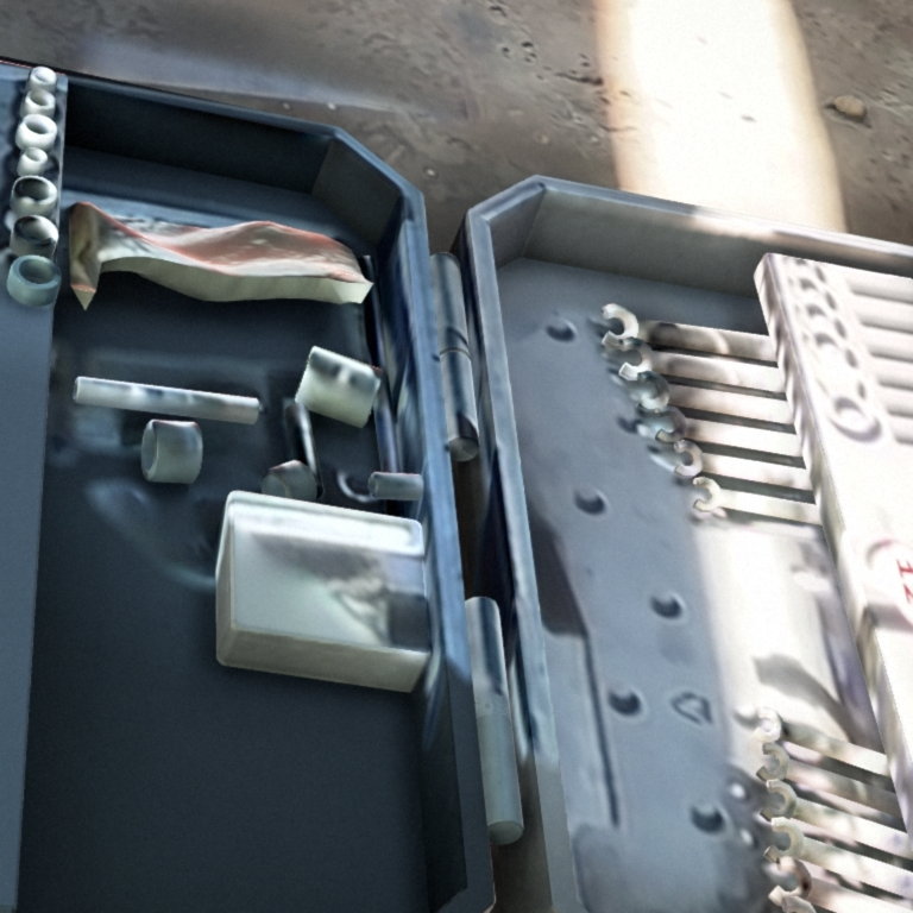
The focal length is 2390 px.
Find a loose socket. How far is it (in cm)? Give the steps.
Pixel: (167, 453)
Opposite edges: (170, 482), (173, 421)
Span in the image = sqrt((173 - 170)**2 + (482 - 421)**2) = 61 px
Physical span ~ 2.4 cm
Depth = focal length * physical span / span in the image = 2390 * 2.4 / 61 = 94.0 cm
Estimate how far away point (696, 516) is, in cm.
103.8
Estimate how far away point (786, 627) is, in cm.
100.8
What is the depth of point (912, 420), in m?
1.07
